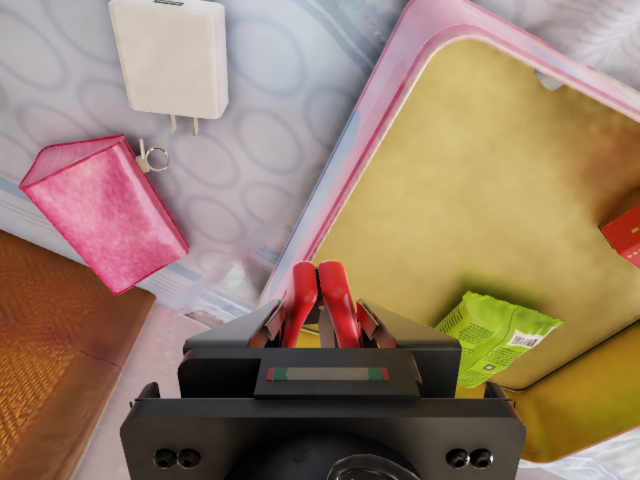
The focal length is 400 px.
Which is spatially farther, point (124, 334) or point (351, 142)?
point (124, 334)

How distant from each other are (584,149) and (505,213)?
5.6cm

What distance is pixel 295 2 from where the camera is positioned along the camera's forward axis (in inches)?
7.92

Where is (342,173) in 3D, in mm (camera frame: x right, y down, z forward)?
(11, -33, 198)

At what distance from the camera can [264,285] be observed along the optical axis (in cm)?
33.9

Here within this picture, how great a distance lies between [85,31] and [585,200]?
302 millimetres

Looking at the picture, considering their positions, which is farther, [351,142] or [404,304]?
[404,304]

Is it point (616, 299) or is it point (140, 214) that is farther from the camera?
point (616, 299)

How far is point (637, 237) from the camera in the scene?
0.704ft

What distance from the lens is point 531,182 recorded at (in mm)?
242

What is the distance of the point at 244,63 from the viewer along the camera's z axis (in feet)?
0.716

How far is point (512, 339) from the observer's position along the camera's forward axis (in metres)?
0.304

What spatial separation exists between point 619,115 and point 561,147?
3.0cm

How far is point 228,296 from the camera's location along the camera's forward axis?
1.159 ft

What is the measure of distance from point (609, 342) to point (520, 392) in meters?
0.103

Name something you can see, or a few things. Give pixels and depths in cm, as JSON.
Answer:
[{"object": "white charger plug", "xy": [168, 48], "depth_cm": 18.9}, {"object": "pink triangular pouch", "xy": [105, 224], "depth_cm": 24.7}, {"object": "red small stapler", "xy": [338, 327], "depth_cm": 17.9}, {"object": "green snack packet", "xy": [493, 320], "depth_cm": 29.9}]

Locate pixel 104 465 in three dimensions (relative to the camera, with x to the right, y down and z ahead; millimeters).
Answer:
(-147, 154, 274)

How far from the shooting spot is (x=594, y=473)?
51.2 centimetres
